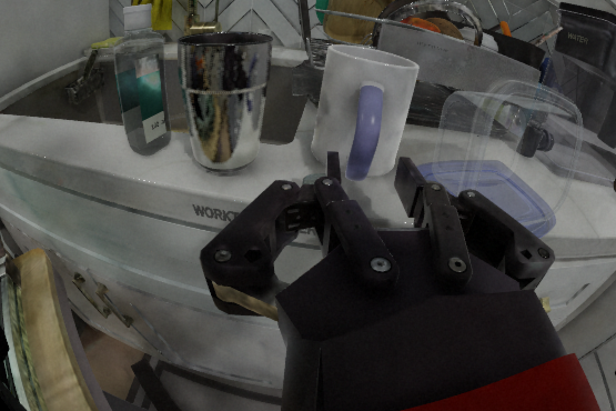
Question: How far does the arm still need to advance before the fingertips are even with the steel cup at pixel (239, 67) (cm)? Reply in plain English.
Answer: Approx. 1.1 centimetres.

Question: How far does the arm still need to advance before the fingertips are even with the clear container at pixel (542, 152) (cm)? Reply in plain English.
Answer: Approx. 4.5 centimetres.

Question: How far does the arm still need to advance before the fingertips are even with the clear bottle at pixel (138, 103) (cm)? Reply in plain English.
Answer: Approx. 2.7 centimetres.

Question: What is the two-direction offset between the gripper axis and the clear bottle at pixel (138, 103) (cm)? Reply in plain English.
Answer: Move 17.4 centimetres left and 4.3 centimetres up.

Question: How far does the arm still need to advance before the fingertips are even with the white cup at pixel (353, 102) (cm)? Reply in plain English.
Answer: Approx. 4.4 centimetres.

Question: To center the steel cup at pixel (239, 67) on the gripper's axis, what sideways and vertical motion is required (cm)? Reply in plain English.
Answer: Go 7.8 centimetres left and 6.3 centimetres up.

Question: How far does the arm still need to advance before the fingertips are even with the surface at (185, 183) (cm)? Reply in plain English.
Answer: Approx. 1.1 centimetres.

